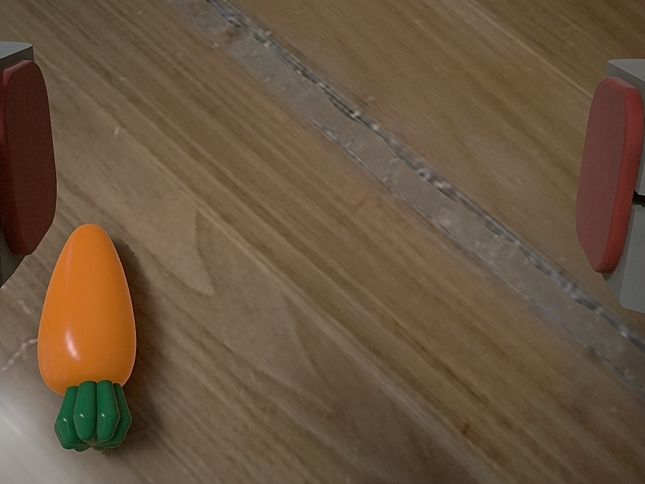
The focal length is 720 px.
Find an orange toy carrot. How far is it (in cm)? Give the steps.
Pixel: (87, 291)
Endpoints: (86, 224), (86, 449)
Span in the image = 449 − 224 = 225 px
True span ≈ 9.0 cm
Depth = focal length × true span ÷ span in the image = 720 × 9.0 ÷ 225 = 28.8 cm
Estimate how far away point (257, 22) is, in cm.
36.5
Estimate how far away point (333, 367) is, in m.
0.30
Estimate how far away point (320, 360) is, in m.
0.30
